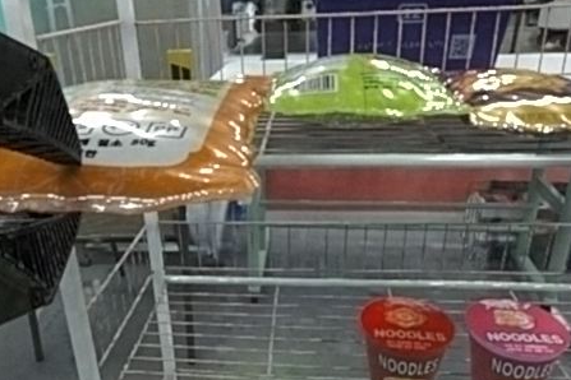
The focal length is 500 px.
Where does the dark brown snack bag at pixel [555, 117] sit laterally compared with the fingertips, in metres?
0.281 metres to the right.

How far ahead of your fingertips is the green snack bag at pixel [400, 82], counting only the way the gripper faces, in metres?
0.238 metres.

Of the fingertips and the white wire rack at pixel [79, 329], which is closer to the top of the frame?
The fingertips.

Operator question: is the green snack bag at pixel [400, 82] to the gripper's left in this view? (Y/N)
N.

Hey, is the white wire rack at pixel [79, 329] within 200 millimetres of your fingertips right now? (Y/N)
N.

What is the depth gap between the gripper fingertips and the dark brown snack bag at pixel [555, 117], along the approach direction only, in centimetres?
21.1 centimetres.

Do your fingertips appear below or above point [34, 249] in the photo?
Above.

